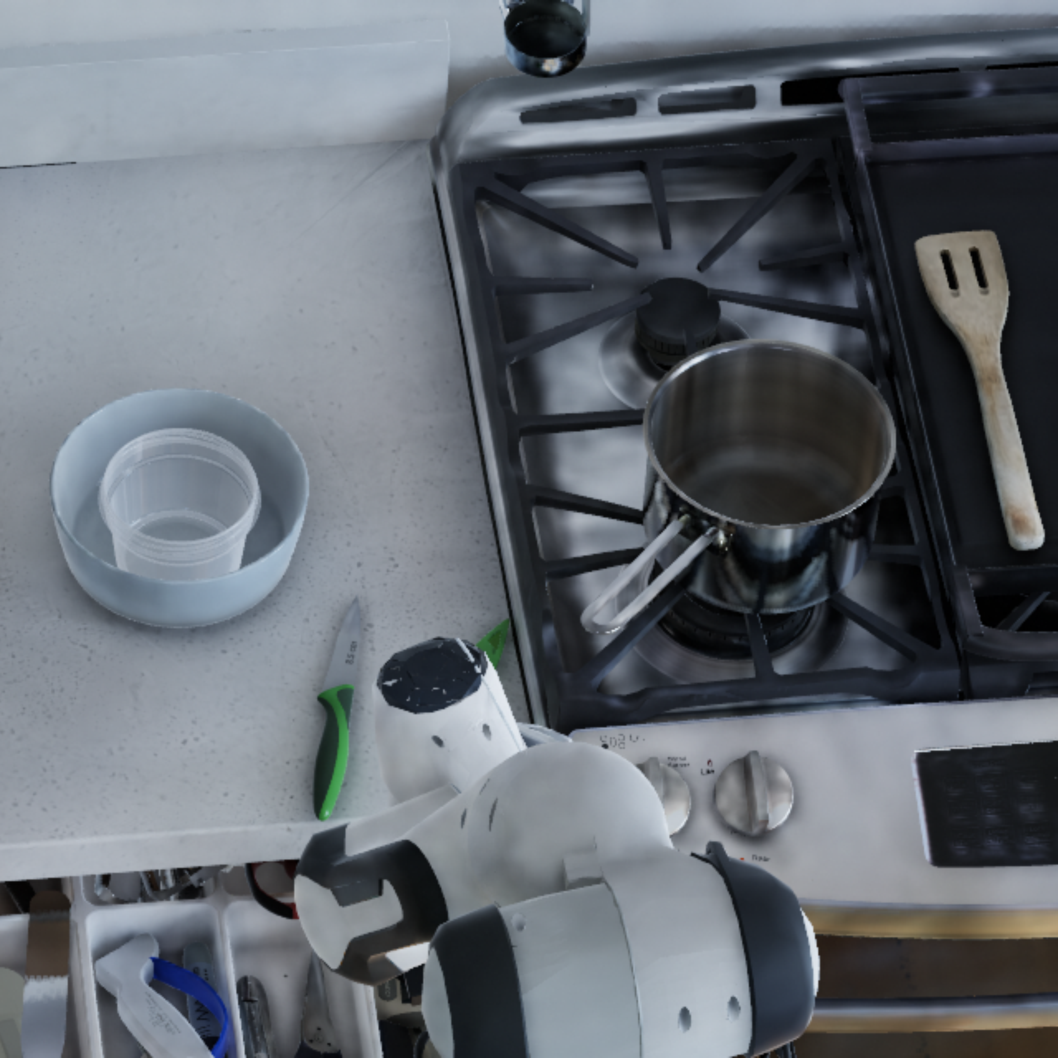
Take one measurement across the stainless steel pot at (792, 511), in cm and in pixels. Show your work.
Physical size ≈ 19.1 cm
Opposite edges: (718, 606), (799, 343)
Size in pixels = √((799 - 718)² + (606 - 343)²) = 275 px
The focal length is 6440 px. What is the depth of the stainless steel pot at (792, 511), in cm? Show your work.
Distance = focal length · physical size / size in pixels = 6440 · 19.1 / 275 = 447.3 cm
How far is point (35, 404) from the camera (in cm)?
454.3
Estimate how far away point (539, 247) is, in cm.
467.8
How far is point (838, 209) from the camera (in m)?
4.63
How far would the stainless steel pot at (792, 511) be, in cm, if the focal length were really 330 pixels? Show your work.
Distance = focal length · physical size / size in pixels = 330 · 19.1 / 275 = 22.9 cm
